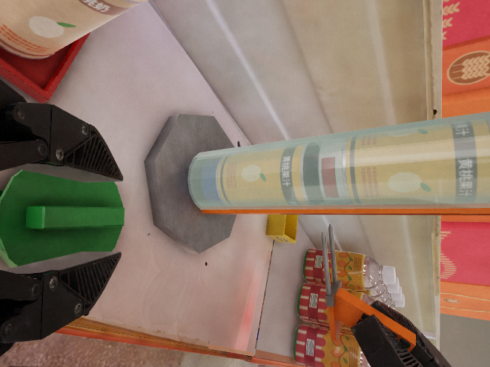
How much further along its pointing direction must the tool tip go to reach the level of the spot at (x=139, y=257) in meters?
0.098
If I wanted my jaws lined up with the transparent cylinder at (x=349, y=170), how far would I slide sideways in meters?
right 0.172
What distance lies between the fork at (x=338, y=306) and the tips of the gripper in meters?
0.227
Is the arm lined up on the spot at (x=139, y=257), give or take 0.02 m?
No.
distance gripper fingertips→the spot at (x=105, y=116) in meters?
0.111
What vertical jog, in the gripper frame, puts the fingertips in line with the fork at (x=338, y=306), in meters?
down 0.086
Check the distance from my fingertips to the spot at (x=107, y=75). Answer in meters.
0.142
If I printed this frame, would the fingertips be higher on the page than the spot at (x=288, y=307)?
Yes.
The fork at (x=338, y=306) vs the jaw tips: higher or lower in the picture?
Lower.
